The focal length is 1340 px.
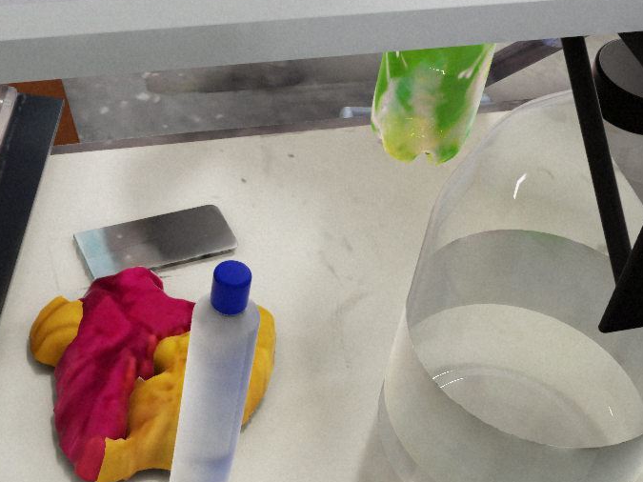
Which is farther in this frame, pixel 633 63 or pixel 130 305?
pixel 130 305

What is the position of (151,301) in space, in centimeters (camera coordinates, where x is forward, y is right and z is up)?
(82.7, -10.5, -3.7)

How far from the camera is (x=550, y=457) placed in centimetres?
69.3

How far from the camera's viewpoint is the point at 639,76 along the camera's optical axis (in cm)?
60.8

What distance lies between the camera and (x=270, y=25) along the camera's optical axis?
34.4cm

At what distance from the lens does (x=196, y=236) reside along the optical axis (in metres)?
0.899

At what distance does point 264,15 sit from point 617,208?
0.165m

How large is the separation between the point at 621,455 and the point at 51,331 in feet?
1.115

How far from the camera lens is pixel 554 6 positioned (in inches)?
14.55

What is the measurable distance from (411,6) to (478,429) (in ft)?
1.246

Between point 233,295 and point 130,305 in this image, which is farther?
point 130,305

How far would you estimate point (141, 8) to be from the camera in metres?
0.339

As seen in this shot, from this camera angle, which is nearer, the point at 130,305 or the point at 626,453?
the point at 626,453

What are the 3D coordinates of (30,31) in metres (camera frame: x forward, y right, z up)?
(0.325, -0.071, 0.051)

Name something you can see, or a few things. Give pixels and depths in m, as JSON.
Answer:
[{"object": "red cloth", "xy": [111, 352], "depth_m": 0.797}]

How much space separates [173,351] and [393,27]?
1.568 feet

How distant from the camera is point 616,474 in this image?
2.363 ft

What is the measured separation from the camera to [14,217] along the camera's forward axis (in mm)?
872
